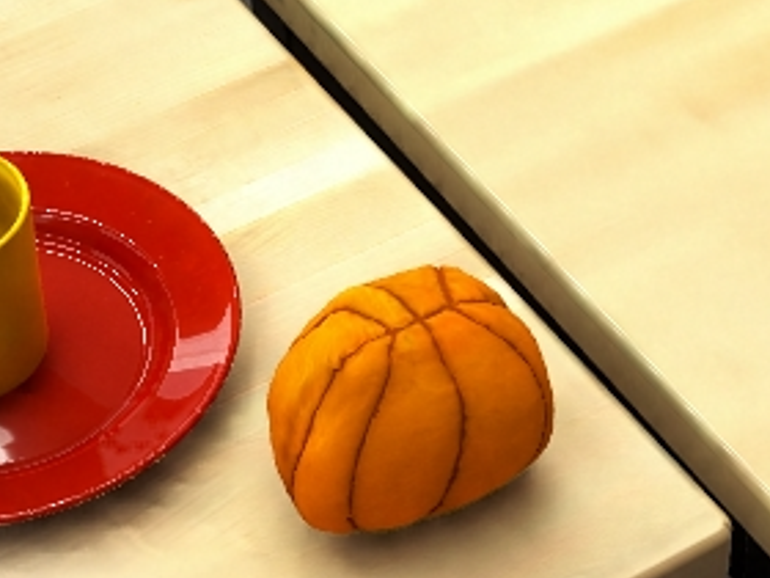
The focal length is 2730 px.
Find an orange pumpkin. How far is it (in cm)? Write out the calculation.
Position in the image: (358, 378)
Opposite edges: (267, 443), (541, 352)
Span in pixels = √((541 - 267)² + (443 - 352)²) = 289 px
Real span ≈ 13.3 cm
Depth = focal length · real span / span in pixels = 2730 · 13.3 / 289 = 125.6 cm
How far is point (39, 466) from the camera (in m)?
1.33
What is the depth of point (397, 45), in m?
1.56
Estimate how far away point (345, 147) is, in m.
1.50
